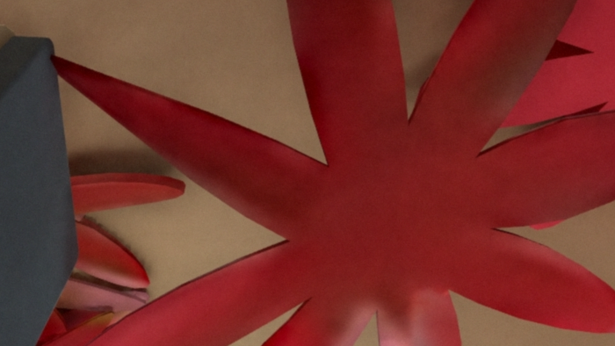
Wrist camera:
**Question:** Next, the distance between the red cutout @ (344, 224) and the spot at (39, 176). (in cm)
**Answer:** 2.5 cm

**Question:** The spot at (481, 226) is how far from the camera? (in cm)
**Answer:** 8.3 cm

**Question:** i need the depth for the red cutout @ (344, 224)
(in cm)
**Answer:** 8.1 cm

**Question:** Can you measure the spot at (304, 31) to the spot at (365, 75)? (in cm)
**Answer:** 0.6 cm

